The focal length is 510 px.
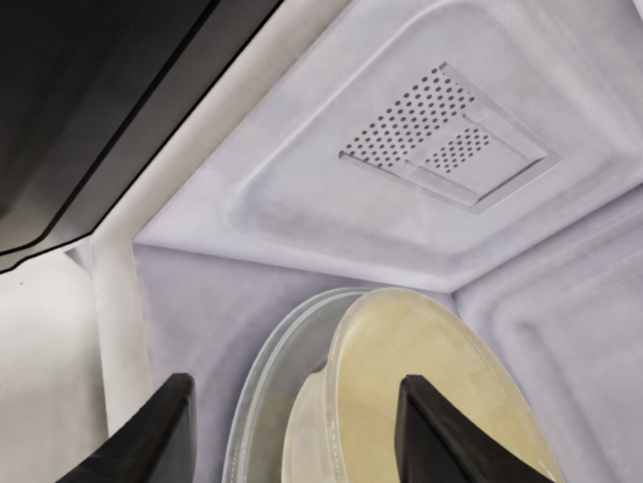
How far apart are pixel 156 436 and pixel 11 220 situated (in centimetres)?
9.7

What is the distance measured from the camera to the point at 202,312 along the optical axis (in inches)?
7.86

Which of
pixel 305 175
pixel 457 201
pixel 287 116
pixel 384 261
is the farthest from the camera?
pixel 384 261

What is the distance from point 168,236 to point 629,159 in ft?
0.786

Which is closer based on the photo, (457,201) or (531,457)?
(531,457)

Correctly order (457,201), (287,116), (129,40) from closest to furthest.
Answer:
(129,40) < (287,116) < (457,201)

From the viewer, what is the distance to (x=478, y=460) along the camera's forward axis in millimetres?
86

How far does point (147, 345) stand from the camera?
0.175 meters

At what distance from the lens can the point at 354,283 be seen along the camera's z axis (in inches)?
11.32

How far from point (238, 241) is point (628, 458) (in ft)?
0.861

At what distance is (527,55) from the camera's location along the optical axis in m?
0.181

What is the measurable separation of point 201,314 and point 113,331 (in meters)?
0.033

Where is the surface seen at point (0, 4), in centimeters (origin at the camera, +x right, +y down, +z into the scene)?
(-5.6, -4.1, 8.8)

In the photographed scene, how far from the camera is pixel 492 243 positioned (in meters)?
0.326

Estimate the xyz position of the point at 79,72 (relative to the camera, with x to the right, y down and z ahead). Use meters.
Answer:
(-0.054, -0.038, 0.114)

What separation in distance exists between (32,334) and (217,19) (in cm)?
14.9

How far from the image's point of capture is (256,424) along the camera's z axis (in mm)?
183

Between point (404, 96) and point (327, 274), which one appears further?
point (327, 274)

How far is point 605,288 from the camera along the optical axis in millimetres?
313

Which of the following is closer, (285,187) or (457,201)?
(285,187)

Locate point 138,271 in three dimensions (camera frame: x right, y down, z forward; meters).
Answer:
(-0.068, 0.011, 0.189)

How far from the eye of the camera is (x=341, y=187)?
22.2 centimetres
